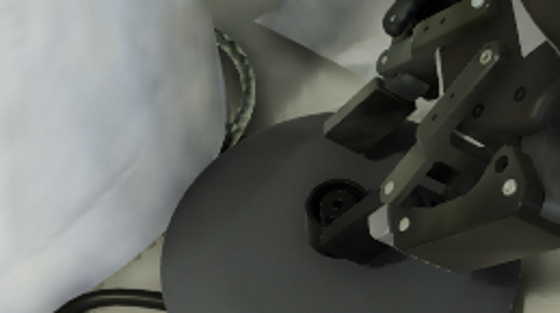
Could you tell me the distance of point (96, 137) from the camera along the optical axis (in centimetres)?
33.0

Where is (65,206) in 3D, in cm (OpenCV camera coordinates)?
(-7.9, 1.8, 33.9)

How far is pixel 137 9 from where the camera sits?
0.317 metres

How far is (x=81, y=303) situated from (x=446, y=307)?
0.144 metres

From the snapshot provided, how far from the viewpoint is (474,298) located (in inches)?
13.02

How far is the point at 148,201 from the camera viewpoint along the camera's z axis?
0.370 meters

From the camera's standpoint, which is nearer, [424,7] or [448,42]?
[448,42]

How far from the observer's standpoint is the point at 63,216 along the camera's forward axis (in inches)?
13.43

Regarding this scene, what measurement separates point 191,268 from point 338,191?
0.065 m

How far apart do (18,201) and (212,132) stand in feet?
0.319

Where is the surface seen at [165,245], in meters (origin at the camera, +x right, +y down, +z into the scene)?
(-0.046, 0.036, 0.369)

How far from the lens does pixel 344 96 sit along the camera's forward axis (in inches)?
17.03

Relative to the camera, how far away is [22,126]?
12.10 inches

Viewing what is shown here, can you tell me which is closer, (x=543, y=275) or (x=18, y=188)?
(x=18, y=188)

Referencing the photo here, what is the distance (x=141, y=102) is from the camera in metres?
0.339

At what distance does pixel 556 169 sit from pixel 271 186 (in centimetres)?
15.2

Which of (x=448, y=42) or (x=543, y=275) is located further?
(x=543, y=275)
